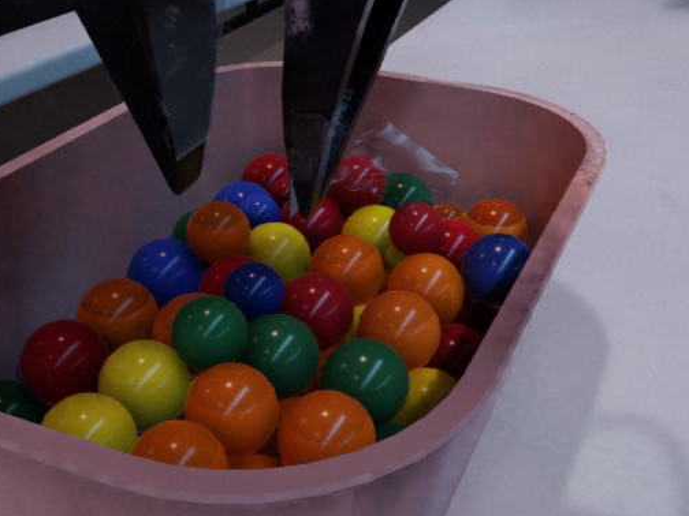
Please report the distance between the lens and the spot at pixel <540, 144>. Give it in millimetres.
about 248 millimeters
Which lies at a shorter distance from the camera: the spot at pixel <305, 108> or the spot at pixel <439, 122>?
the spot at pixel <305, 108>
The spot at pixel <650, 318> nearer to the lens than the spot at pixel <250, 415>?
no
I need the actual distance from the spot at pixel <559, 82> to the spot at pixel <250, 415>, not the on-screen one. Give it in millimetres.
about 287 millimeters
